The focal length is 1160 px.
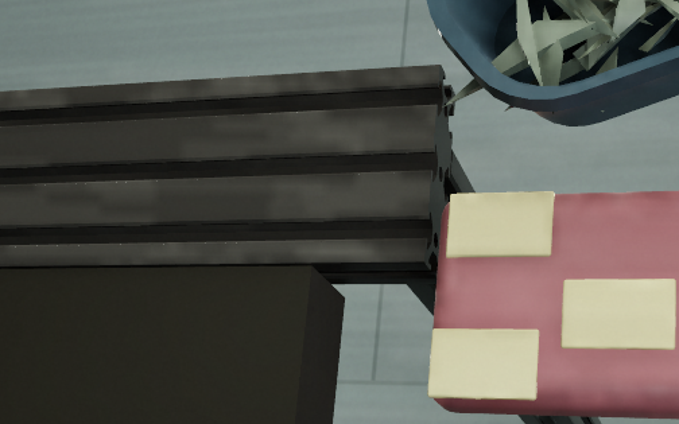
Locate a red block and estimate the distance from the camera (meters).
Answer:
(596, 341), 0.406 meters

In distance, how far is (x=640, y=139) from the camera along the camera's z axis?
126.7cm

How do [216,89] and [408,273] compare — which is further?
[216,89]

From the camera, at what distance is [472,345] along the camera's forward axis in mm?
420

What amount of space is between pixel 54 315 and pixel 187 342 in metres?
0.07

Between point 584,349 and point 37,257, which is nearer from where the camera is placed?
point 584,349

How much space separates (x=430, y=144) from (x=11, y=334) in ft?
0.67

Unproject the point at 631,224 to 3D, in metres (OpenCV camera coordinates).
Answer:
(0.106, 0.004, 0.419)

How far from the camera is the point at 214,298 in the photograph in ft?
1.61

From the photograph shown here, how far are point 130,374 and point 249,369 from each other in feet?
0.18

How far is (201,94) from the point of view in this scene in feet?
1.74

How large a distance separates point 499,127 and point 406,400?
1.088 feet

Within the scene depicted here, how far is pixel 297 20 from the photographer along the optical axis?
1469 millimetres

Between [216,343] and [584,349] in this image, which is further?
[216,343]

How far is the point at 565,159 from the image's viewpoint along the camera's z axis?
1.29 m

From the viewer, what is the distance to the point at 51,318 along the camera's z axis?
514 mm

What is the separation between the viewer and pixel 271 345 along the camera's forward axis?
1.561ft

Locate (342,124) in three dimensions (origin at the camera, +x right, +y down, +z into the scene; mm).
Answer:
(2, -37, 501)
